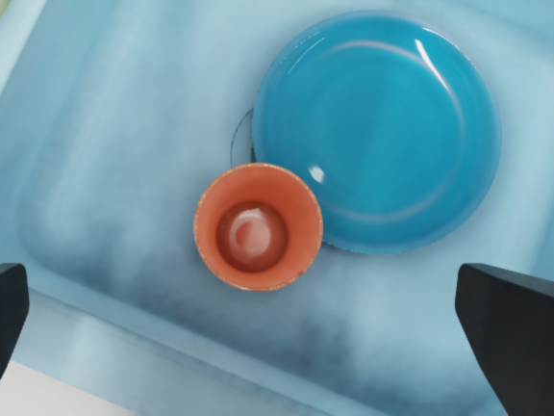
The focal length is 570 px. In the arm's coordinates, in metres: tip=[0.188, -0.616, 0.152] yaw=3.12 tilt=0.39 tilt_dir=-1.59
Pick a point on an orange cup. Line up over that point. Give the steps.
Orange cup: pixel (257, 236)
Where the gripper would land: (237, 285)
Error right in the image ≈ 0.009 m
Error up in the image ≈ 0.019 m
Image right, in the arm's axes = (cos(yaw), sin(yaw)) = (cos(3.12), sin(3.12)) = (-1.000, 0.022)
Image up, in the arm's axes = (-sin(yaw), cos(yaw)) = (-0.022, -1.000)
Move = error right × image right + error up × image up = 0.009 × (-1.000, 0.022) + 0.019 × (-0.022, -1.000) = (-0.009, -0.019) m
New position = tip + move = (0.188, -0.616) + (-0.009, -0.019) = (0.179, -0.635) m
Length of the move = √((-0.009)² + (-0.019)²) = 0.021 m
Lined up already (within 0.02 m)? 0.021 ≥ 0.02, so no
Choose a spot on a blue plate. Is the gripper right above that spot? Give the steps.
Blue plate: pixel (370, 158)
Where the gripper would land: (237, 285)
Error right in the image ≈ 0.055 m
Error up in the image ≈ 0.051 m
Image right, in the arm's axes = (cos(yaw), sin(yaw)) = (cos(3.12), sin(3.12)) = (-1.000, 0.022)
Image up, in the arm's axes = (-sin(yaw), cos(yaw)) = (-0.022, -1.000)
Move = error right × image right + error up × image up = 0.055 × (-1.000, 0.022) + 0.051 × (-0.022, -1.000) = (-0.056, -0.050) m
New position = tip + move = (0.188, -0.616) + (-0.056, -0.050) = (0.132, -0.666) m
Length of the move = √((-0.056)² + (-0.050)²) = 0.075 m
Lined up (within 0.02 m)? 0.075 ≥ 0.02, so no
